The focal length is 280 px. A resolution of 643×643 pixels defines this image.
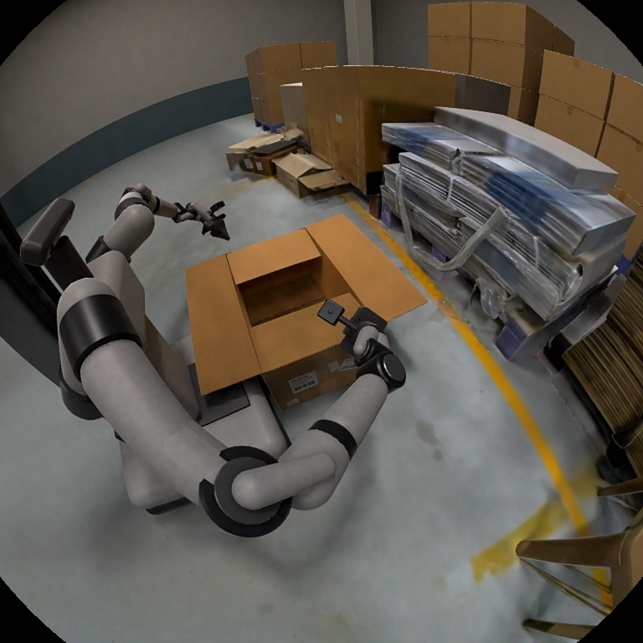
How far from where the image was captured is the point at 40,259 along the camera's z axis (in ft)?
0.730

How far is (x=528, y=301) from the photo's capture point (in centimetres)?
69.4

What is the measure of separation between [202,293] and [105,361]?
0.683m

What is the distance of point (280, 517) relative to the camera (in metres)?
0.209

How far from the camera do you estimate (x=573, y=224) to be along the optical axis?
465 mm

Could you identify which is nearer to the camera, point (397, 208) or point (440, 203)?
point (440, 203)

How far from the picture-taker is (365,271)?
842 millimetres

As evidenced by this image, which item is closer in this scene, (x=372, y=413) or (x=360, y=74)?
(x=372, y=413)

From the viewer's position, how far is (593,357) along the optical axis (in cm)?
60.5

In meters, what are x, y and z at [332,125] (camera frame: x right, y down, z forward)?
(0.066, -1.140, 1.369)

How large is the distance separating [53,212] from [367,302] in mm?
739

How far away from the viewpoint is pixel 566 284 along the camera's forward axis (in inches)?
21.44

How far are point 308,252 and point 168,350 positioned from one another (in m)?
0.577

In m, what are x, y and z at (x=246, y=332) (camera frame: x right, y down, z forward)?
(-0.200, 0.030, 0.736)

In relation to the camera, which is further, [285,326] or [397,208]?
[397,208]

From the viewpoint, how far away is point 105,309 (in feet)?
0.755

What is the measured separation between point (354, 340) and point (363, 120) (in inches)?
42.61
